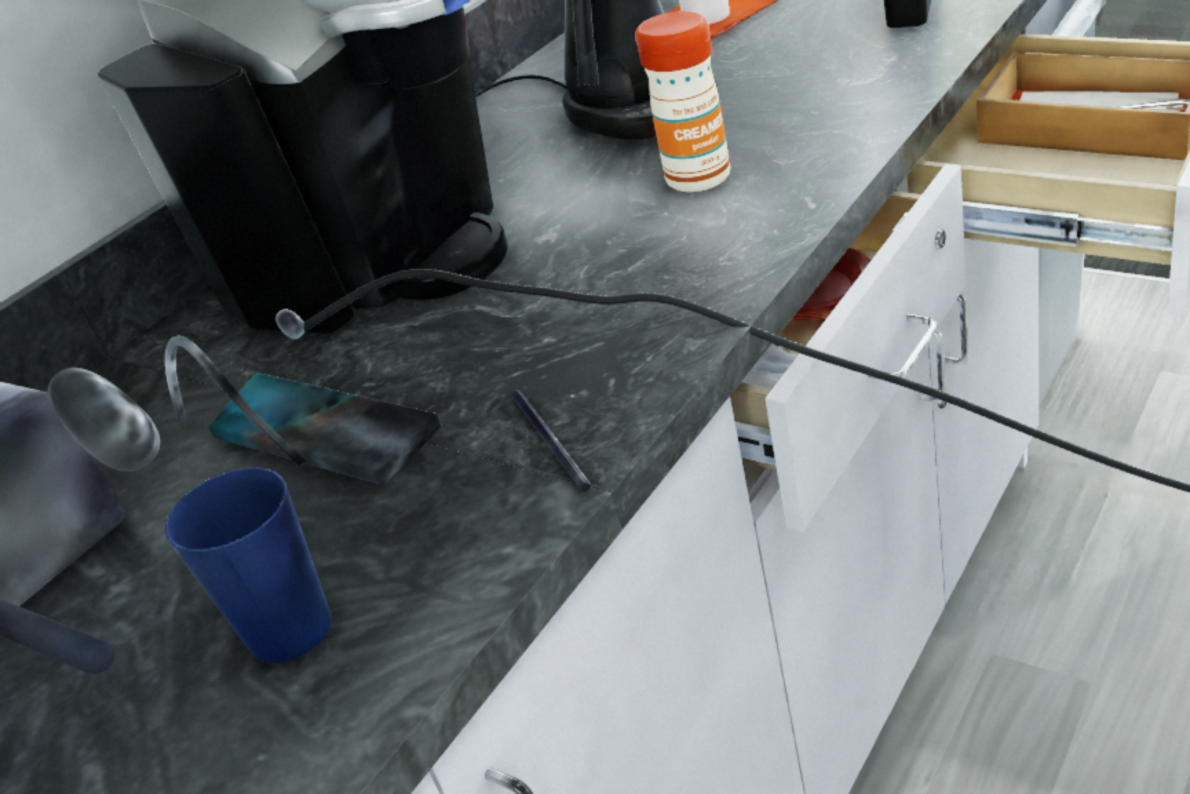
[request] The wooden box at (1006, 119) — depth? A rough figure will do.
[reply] 1.6m.
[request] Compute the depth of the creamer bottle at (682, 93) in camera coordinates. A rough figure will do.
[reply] 1.2m.
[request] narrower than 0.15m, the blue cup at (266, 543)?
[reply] Yes.
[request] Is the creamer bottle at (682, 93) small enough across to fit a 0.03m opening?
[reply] No.
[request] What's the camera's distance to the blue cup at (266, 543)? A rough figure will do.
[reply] 0.8m.
